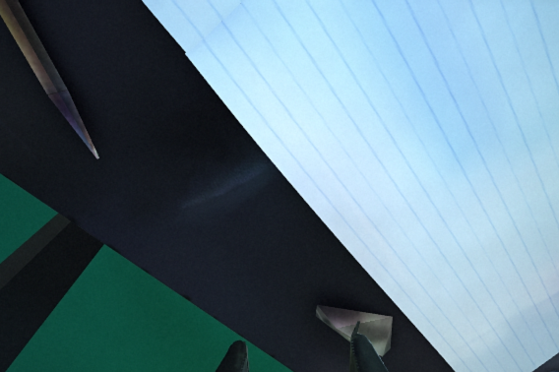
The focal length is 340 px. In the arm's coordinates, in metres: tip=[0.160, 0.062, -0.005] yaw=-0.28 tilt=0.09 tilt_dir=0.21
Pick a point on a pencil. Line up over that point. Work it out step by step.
Pencil: at (18, 25)
Spot straight below the gripper: (288, 213)
Gap right in the picture ≈ -0.091 m
Gap up in the picture ≈ 0.082 m
Picture right, in the arm's axes = (cos(yaw), sin(yaw)) = (cos(-0.28), sin(-0.28)) = (0.961, -0.276)
Picture up, in the arm's axes = (-sin(yaw), cos(yaw)) = (0.276, 0.961)
Move = gap right × picture right + gap up × picture up = -0.091 × (0.961, -0.276) + 0.082 × (0.276, 0.961) = (-0.065, 0.104) m
Target = tip + move = (0.160, 0.062) + (-0.065, 0.104) = (0.095, 0.166) m
Distance to move = √((-0.065)² + 0.104²) = 0.123 m
Lined up to begin with (within 0.02 m)? 0.123 ≥ 0.02, so no
